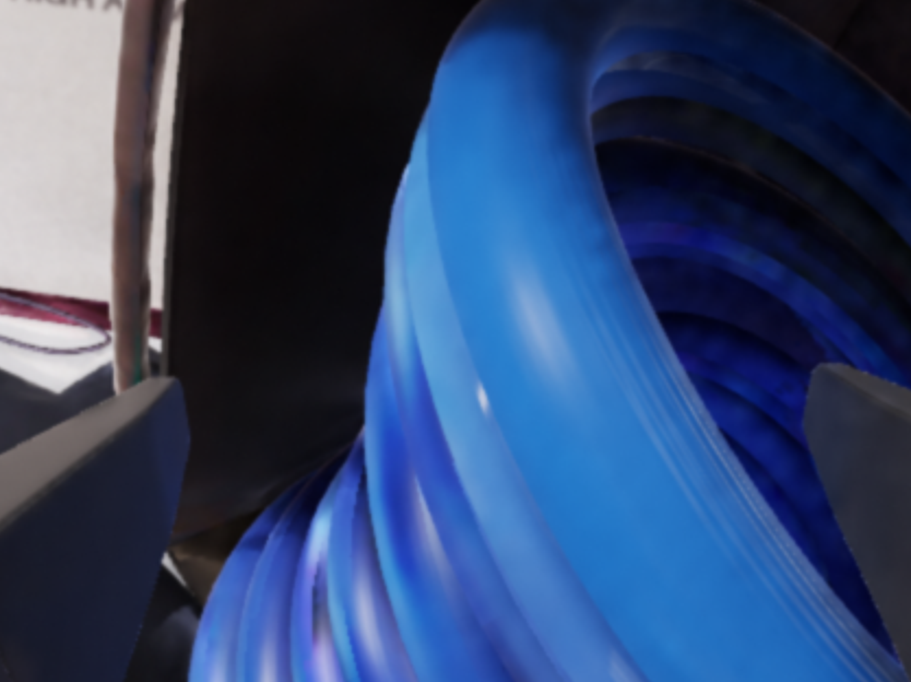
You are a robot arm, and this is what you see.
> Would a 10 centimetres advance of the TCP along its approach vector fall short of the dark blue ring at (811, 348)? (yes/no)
yes
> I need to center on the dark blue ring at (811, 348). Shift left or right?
right
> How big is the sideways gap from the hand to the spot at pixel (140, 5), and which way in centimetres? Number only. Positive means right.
-7.4
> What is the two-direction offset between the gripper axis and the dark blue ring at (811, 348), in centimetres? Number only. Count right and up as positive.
(18.1, -11.0)
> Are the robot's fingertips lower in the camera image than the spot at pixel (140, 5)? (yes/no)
yes
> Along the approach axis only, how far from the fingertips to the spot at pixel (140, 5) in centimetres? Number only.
8.9
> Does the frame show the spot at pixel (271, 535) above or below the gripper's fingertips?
below
